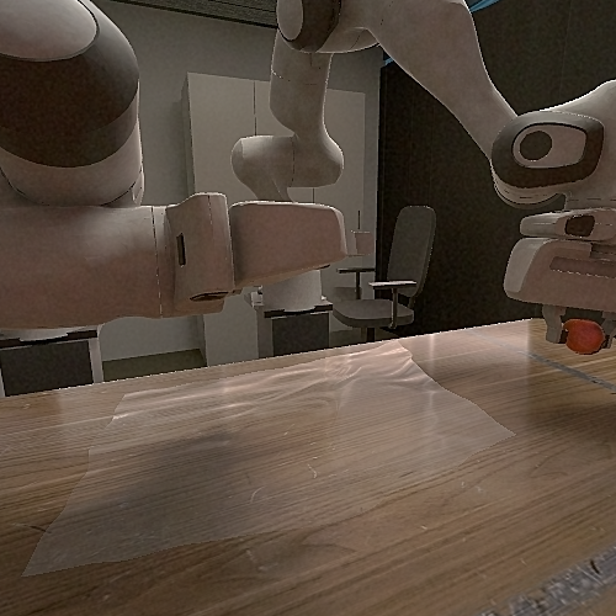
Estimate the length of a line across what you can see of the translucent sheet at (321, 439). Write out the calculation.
Real size ≈ 42.7 cm
Edges: (74, 488), (480, 409)
Apparent size = √((480 − 74)² + (488 − 409)²) = 414 px
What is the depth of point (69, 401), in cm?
50.7
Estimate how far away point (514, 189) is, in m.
0.477
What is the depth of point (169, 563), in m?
0.274
